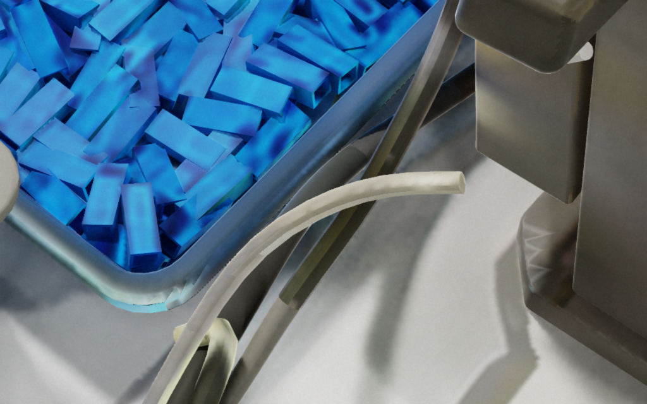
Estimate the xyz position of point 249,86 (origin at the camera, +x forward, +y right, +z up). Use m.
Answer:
(0.596, -0.021, 0.033)

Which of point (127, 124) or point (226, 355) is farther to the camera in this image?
point (127, 124)

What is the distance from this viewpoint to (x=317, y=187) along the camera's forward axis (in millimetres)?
546

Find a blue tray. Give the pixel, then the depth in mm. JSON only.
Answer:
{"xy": [206, 266], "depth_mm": 548}

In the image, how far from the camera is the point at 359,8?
2.026 feet

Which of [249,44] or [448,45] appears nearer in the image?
[448,45]

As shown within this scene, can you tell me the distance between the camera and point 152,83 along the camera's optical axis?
0.60 m

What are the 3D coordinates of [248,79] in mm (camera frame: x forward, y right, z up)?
(597, -22, 35)

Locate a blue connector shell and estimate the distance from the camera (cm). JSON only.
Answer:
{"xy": [194, 77], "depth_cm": 60.3}

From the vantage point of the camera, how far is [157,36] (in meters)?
0.61

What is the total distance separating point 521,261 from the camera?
58.6cm

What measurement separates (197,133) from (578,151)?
0.410 ft

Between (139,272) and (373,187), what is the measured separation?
163mm

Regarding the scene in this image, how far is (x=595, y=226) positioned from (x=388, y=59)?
8.3 centimetres

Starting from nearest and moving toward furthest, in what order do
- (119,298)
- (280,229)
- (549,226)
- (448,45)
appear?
1. (280,229)
2. (448,45)
3. (119,298)
4. (549,226)

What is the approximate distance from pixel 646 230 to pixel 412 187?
12.2cm

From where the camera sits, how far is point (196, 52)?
0.61 m

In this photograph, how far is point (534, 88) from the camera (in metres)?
0.50

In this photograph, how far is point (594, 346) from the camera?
22.54 inches
